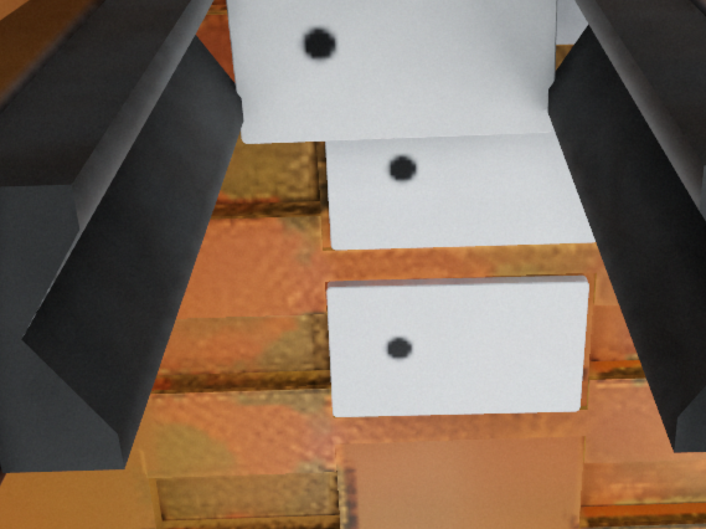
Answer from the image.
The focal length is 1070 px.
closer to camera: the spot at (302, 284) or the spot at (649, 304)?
the spot at (649, 304)
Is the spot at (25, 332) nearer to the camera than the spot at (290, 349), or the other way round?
the spot at (25, 332)
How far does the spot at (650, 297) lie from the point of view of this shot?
73 millimeters
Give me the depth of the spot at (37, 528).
165 millimeters
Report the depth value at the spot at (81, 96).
70 millimeters
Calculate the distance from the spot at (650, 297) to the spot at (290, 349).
86 millimeters
